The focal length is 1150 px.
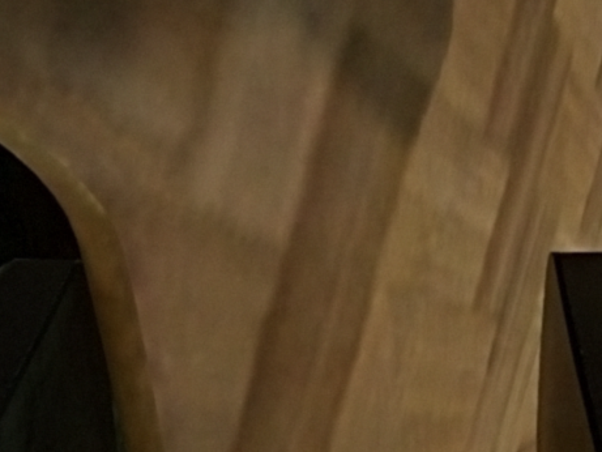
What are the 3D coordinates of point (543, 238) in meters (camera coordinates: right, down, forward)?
(0.035, 0.002, 0.163)

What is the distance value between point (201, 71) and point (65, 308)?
0.023 metres

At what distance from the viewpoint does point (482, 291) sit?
0.139 metres

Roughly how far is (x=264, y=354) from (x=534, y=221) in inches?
3.08

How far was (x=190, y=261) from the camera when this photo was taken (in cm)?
7.3

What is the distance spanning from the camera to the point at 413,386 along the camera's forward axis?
122mm

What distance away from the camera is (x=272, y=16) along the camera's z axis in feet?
0.249

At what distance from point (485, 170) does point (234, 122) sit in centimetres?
6.0

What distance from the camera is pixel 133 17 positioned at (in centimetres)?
6.2

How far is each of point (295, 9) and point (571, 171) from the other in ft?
0.327

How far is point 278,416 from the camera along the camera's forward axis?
9.2cm

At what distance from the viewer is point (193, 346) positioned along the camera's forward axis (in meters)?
0.076

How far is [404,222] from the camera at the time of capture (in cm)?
10.8

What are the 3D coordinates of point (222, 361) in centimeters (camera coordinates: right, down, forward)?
(-0.5, 0.9, 8.0)

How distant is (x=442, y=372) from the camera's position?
0.131m

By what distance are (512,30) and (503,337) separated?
47 millimetres

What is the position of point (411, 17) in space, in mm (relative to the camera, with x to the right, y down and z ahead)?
(9, -18, 98)
